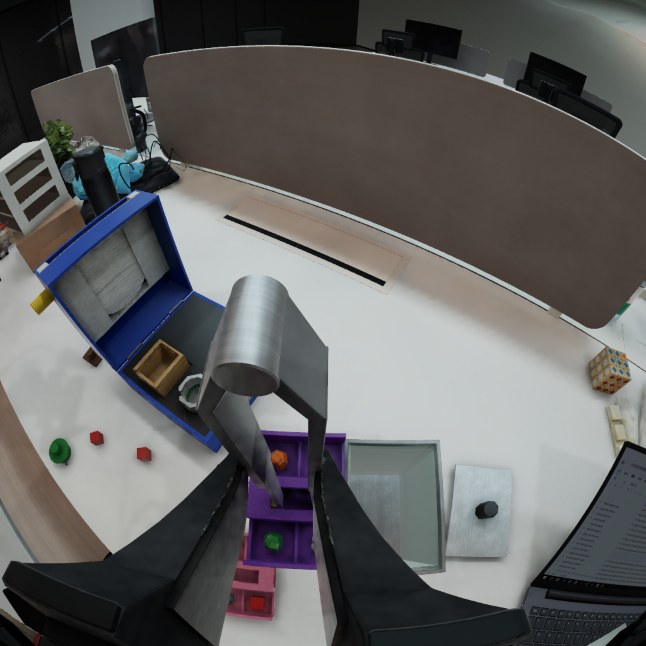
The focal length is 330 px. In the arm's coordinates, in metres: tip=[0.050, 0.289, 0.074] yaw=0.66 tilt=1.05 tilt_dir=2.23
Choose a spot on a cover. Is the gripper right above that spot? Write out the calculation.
Cover: at (491, 511)
Spot straight below the gripper: (298, 502)
Error right in the picture ≈ 0.215 m
Error up in the picture ≈ -0.012 m
Picture right, in the arm's axes = (cos(yaw), sin(yaw)) = (cos(0.66), sin(0.66)) = (0.790, 0.613)
Picture up, in the arm's axes = (-sin(yaw), cos(yaw)) = (-0.613, 0.790)
Move = error right × picture right + error up × picture up = 0.215 × (0.790, 0.613) + (-0.012) × (-0.613, 0.790) = (0.177, 0.122) m
Target = tip + move = (0.050, 0.289) + (0.177, 0.122) = (0.227, 0.411) m
Length of the move = √(0.177² + 0.122²) = 0.215 m
Lined up (within 0.02 m)? 0.215 ≥ 0.02, so no
